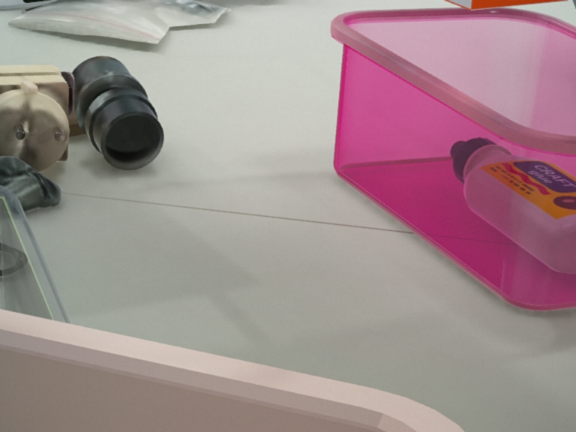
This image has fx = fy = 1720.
the grey plastic pipe coupling @ <114, 123> depth value (centimetres): 75.0
the spot at <16, 67> ↔ the grey plastic pipe coupling @ <114, 123> distance (centimetres): 5.3
camera range to the spot at <71, 332> (centimetres): 29.3
the spot at <354, 34> z distance from camera (centimetres): 73.2
depth order the spot at <214, 20> vs the spot at <34, 409> - farther: spot at <214, 20>
farther of the spot at <21, 150> and the spot at <108, 349>: spot at <21, 150>
the spot at <16, 67> range from camera (centimetres): 76.4
